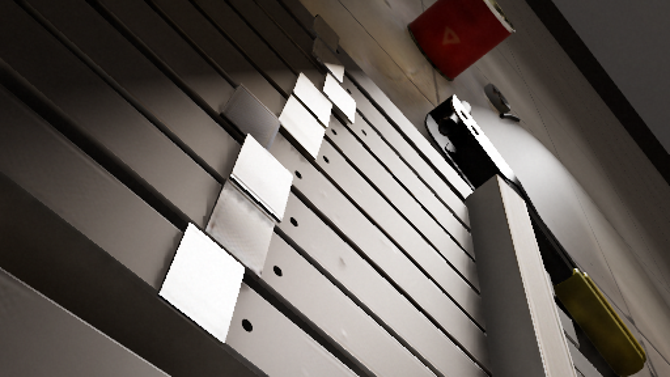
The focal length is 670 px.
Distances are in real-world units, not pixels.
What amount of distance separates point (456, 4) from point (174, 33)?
437 millimetres

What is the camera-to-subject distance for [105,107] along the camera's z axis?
164mm

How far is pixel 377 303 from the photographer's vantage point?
0.21 meters

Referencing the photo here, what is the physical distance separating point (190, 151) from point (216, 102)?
32 millimetres

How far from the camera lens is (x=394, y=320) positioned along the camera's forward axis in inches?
8.51

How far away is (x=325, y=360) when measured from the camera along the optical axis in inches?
6.86

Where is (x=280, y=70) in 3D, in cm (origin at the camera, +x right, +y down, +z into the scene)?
(-2.2, -4.7, 26.6)

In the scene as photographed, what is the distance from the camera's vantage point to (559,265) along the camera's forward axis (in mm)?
470

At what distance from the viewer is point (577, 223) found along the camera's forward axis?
73.6 cm

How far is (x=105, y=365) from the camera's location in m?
0.12

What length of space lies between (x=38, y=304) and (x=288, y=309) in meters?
0.07

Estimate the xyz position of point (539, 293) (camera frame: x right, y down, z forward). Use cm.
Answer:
(8.6, 4.4, 28.2)

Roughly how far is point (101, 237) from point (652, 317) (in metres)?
0.75

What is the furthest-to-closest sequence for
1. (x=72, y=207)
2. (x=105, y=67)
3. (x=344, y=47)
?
1. (x=344, y=47)
2. (x=105, y=67)
3. (x=72, y=207)

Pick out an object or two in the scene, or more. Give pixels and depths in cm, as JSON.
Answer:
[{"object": "small metal bracket", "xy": [255, 228], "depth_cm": 18.1}, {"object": "red can", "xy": [444, 35], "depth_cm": 61.0}]

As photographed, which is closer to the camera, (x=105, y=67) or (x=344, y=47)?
(x=105, y=67)

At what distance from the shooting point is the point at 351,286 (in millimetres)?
207

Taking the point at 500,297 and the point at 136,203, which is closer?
the point at 136,203
